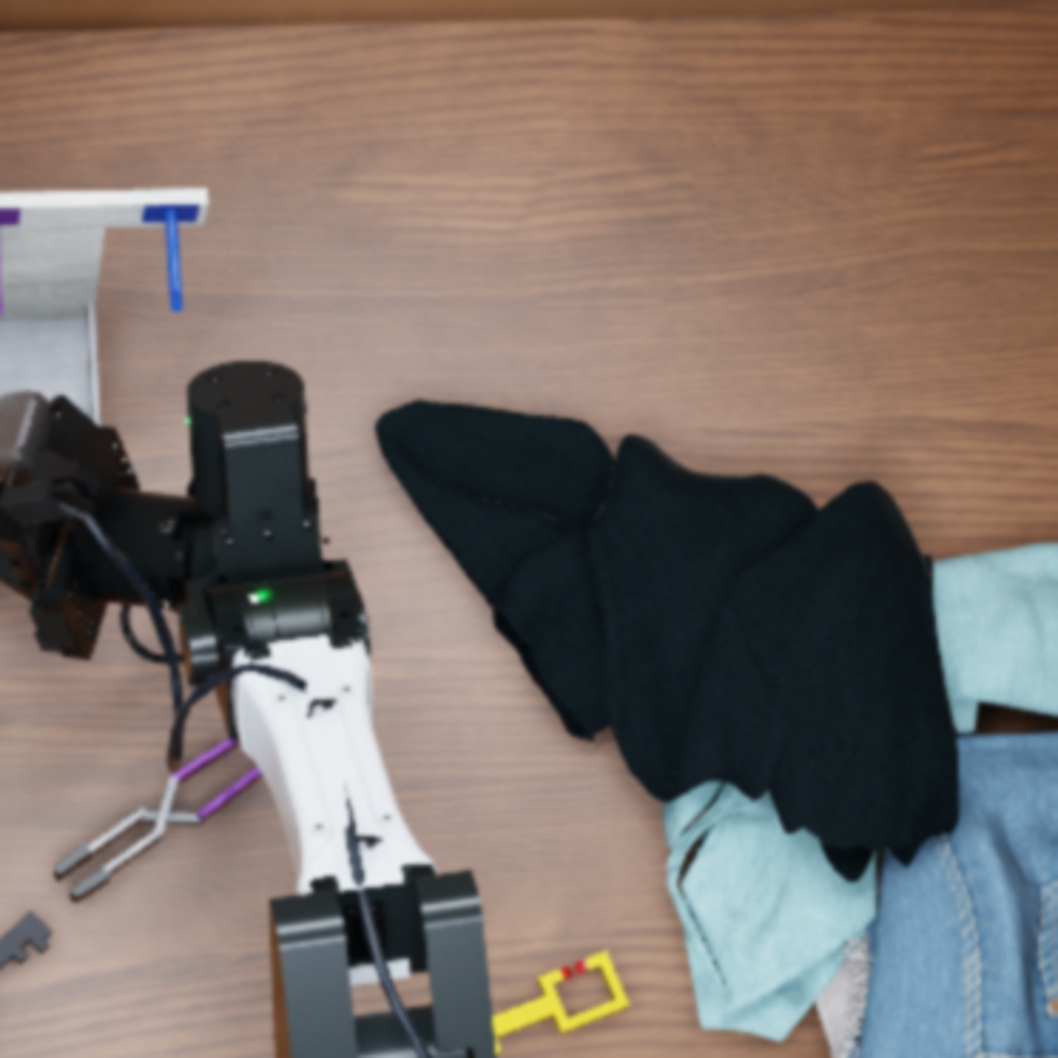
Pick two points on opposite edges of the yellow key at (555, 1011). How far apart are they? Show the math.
True span ≈ 3.2 cm
Opposite edges: (541, 975), (564, 1032)
Apparent span = sqrt((564 - 541)^2 + (1032 - 975)^2) = 61 px
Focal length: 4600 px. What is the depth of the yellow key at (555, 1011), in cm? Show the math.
Depth = focal length * true span / apparent span = 4600 * 3.2 / 61 = 241.3 cm
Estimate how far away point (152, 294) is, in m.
2.550
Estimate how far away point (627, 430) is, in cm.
255.3
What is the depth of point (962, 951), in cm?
240.4
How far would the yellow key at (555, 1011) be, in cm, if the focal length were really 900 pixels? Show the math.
Depth = focal length * true span / apparent span = 900 * 3.2 / 61 = 47.2 cm
